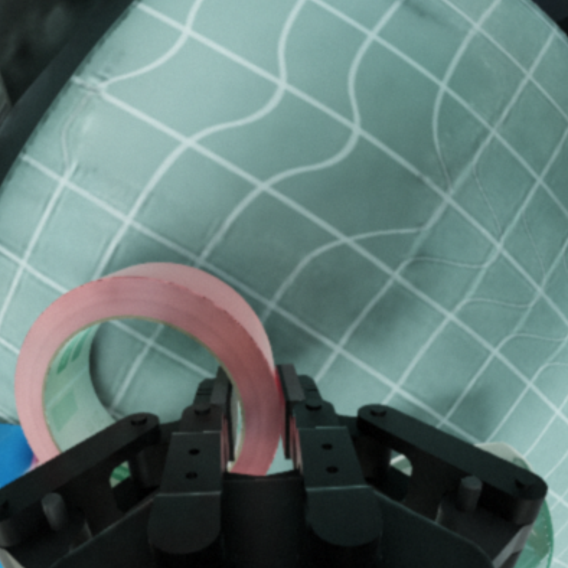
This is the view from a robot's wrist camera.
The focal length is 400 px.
1. Please determine how far apart the spot at (129, 284) and the red tape roll seen at (48, 366) are. Measure in cm.
Approximately 4.3 cm.
2. From this vantage point, how far off is the red tape roll seen at (48, 366) (cm)?
Maybe 12.0 cm.
3. i need the depth for the spot at (446, 487)
Measure in cm.
It's about 8.1 cm away.
4. What's the distance from my viewpoint to the spot at (348, 467) (cm)?
About 7.4 cm.
5. Depth to the spot at (333, 379), please. Measure in cm.
The depth is 19.1 cm.
6. How far off is the spot at (333, 379) from the spot at (139, 327) (cm)?
9.8 cm
